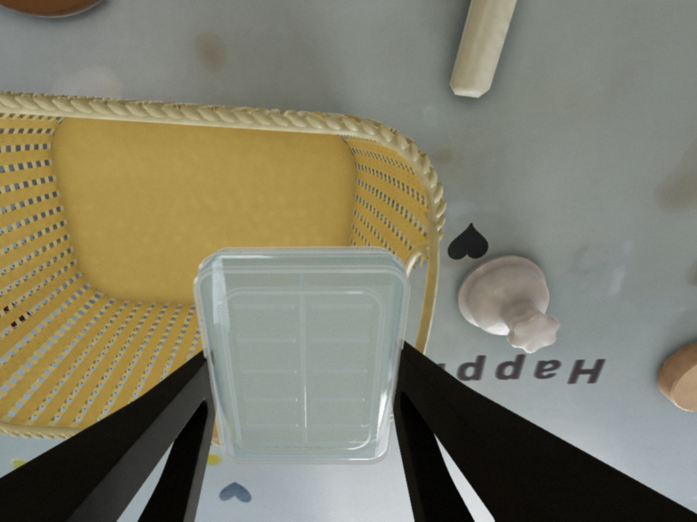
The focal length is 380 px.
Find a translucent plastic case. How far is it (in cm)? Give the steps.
Pixel: (288, 387)
Endpoints: (204, 355), (400, 355)
Span in the image = 400 − 204 = 196 px
True span ≈ 5.3 cm
Depth = focal length × true span ÷ span in the image = 380 × 5.3 ÷ 196 = 10.3 cm
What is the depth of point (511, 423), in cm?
6.2
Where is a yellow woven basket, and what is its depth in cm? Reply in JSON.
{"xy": [297, 188], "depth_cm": 20.6}
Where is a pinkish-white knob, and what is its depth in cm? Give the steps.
Pixel: (484, 301)
Endpoints: (495, 334), (534, 263)
Span in the image = √((534 − 495)² + (334 − 263)²) = 81 px
True span ≈ 4.8 cm
Depth = focal length × true span ÷ span in the image = 380 × 4.8 ÷ 81 = 22.5 cm
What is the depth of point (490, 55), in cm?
16.1
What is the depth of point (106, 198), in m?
0.209
